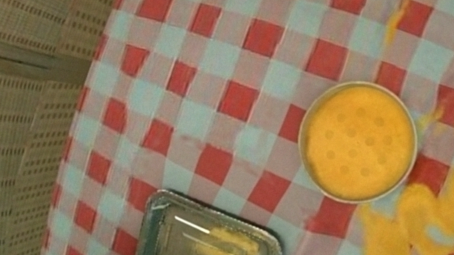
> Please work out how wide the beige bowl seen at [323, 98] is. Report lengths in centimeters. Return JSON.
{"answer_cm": 11.7}
